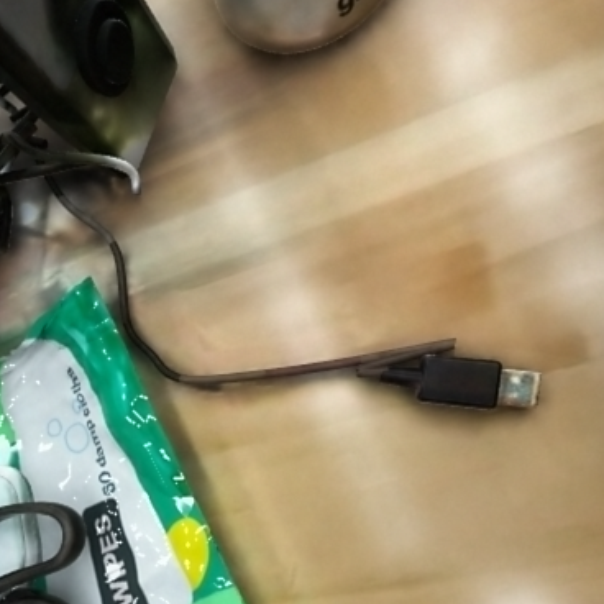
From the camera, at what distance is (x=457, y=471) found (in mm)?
154

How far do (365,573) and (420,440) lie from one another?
5.5 cm

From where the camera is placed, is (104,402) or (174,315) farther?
(174,315)

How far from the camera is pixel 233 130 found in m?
0.204

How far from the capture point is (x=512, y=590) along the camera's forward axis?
0.141 m

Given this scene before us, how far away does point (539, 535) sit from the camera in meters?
0.146

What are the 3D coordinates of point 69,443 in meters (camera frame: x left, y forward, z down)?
(0.100, 0.158, 0.061)

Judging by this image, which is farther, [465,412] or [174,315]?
[174,315]

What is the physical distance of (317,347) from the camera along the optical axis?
0.173 metres

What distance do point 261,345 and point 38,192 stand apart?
0.451 feet

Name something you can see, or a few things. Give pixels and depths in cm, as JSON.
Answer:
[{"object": "black cable", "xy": [514, 389], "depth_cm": 15.4}]

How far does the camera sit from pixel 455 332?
16.9 centimetres

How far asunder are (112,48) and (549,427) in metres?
0.203

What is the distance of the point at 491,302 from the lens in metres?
0.171

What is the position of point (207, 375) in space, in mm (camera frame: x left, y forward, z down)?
(42, 175, 34)

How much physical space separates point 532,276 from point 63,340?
7.08 inches

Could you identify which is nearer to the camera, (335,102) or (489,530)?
(489,530)

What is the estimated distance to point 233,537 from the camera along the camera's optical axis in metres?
0.154
